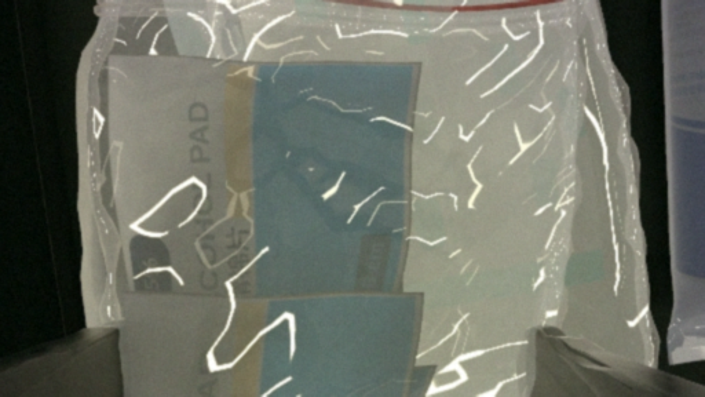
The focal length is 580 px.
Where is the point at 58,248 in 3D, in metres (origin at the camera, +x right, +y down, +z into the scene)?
(-0.080, 0.014, 0.159)

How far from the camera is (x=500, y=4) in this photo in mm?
99

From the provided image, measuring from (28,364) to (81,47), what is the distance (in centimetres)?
10.9

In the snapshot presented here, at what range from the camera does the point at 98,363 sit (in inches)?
3.40

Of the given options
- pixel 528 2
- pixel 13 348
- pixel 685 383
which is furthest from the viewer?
pixel 13 348

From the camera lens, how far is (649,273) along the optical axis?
15.6 cm

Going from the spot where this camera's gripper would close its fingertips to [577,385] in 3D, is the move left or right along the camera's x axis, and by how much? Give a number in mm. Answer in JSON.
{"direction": "right", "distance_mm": 35}

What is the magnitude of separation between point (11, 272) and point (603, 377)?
0.141 metres

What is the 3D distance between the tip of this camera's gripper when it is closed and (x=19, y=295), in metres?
0.095

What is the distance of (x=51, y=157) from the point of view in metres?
0.157

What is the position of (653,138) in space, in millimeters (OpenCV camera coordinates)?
(78, -16, 151)

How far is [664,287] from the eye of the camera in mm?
156

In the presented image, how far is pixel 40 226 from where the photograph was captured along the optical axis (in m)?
0.159

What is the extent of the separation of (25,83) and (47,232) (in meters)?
0.041

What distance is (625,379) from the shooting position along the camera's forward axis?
0.222ft

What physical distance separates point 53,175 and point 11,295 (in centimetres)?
3.3

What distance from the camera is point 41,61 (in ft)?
0.509

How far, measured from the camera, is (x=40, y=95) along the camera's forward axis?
0.155 metres

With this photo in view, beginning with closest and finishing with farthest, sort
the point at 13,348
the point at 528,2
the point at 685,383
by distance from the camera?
the point at 685,383 < the point at 528,2 < the point at 13,348

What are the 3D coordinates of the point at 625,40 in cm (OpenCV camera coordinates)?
(7.0, -4.0, 14.9)

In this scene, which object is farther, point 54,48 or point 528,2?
point 54,48

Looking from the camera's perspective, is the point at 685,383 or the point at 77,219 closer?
the point at 685,383

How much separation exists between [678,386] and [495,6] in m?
0.064

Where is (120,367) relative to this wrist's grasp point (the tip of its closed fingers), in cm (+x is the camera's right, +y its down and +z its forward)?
(-3.3, 0.8, -0.9)

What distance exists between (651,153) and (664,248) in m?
0.026

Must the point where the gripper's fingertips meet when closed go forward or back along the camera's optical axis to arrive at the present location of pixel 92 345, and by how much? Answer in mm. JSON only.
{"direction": "back", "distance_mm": 19}
